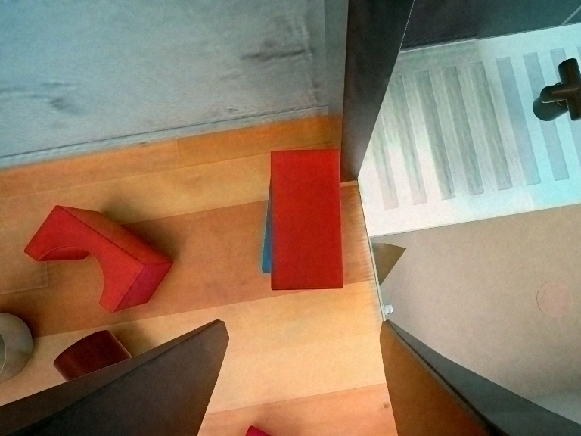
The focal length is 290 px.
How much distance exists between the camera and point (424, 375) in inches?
2.28

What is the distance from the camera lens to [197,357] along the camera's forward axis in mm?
87

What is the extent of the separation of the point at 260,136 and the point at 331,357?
5.65 inches

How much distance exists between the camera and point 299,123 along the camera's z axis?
189mm

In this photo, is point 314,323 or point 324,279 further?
point 314,323

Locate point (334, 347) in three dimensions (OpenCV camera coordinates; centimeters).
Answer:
(2.7, 7.7, 17.1)

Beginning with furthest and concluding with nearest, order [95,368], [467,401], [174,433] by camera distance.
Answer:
[95,368] → [174,433] → [467,401]

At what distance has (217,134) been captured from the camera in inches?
7.70

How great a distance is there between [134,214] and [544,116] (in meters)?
0.265

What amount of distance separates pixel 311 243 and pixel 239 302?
3.28 inches

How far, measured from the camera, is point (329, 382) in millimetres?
170

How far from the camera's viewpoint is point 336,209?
121mm

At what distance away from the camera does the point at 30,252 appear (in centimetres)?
17.1

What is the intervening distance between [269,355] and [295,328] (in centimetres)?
2.2

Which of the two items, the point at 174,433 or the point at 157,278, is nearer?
the point at 174,433

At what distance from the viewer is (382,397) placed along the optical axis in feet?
0.540

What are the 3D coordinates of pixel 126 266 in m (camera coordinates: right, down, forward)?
(-0.083, 0.025, 0.163)
